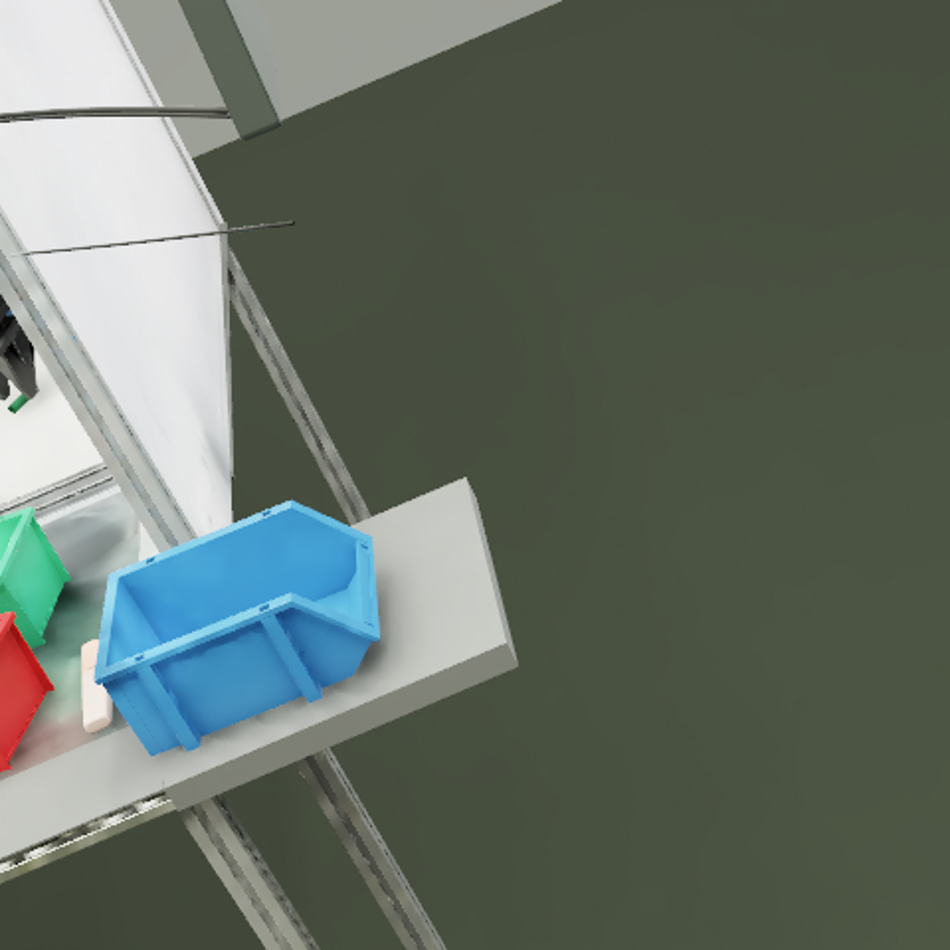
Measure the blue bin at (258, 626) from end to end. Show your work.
True size ≈ 23.3 cm
Opposite edges: (95, 684), (373, 571)
Size in pixels = sqrt((373 - 95)^2 + (684 - 571)^2) = 300 px
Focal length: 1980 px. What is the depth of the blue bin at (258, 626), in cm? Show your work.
Depth = focal length * true size / size in pixels = 1980 * 23.3 / 300 = 153.8 cm
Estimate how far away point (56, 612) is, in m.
1.791
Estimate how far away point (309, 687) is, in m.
1.517
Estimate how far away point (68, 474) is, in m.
2.040
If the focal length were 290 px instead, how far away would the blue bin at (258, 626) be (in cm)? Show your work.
Depth = focal length * true size / size in pixels = 290 * 23.3 / 300 = 22.5 cm
